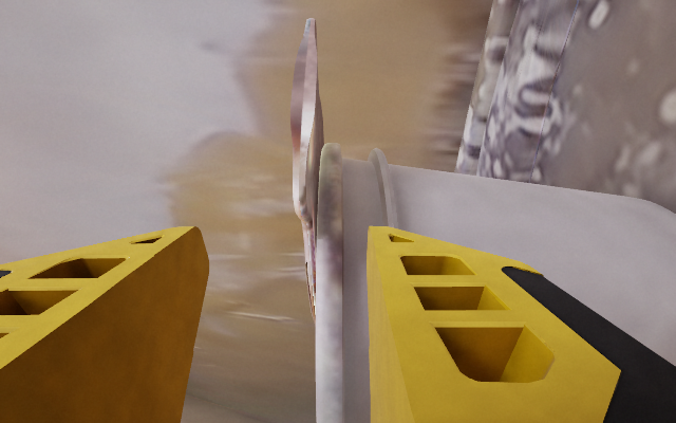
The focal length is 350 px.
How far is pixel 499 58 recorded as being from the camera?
1.123ft

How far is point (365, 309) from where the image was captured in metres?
0.136

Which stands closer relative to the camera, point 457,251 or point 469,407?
point 469,407

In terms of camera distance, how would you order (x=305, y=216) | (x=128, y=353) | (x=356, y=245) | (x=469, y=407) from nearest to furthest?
1. (x=469, y=407)
2. (x=128, y=353)
3. (x=305, y=216)
4. (x=356, y=245)

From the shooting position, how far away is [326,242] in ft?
0.440

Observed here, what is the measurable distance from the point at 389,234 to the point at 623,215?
167 millimetres

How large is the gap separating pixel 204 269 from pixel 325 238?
5.6 centimetres

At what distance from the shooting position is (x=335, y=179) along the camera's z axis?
0.152 metres

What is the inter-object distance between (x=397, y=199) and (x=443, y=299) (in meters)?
0.110

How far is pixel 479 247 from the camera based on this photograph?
0.151 m

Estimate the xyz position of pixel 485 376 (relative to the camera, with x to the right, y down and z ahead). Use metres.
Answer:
(0.020, 0.022, 0.046)

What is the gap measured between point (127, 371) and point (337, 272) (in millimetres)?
83

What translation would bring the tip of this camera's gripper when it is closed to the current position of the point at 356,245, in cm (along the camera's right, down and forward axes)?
(2.1, 0.7, 5.6)

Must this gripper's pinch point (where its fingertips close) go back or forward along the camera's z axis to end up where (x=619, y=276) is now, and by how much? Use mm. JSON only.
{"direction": "forward", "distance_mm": 68}

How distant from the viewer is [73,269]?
0.062m

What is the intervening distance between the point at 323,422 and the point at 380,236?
93 millimetres

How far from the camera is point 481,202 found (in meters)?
0.168

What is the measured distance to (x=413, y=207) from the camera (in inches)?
6.23

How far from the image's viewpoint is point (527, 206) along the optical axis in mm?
170

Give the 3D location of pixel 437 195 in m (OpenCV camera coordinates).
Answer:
(0.048, -0.008, 0.167)

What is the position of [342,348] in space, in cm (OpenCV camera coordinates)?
(0.2, 5.0, 12.7)

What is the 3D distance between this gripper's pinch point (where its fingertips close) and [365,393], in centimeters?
8.6

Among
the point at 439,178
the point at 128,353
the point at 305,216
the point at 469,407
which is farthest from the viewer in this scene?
the point at 439,178

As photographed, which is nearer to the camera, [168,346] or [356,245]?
[168,346]

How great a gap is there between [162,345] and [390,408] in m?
0.046

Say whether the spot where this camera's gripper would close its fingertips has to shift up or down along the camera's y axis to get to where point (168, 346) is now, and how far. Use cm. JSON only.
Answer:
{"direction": "down", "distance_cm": 1.9}

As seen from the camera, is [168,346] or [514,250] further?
[514,250]
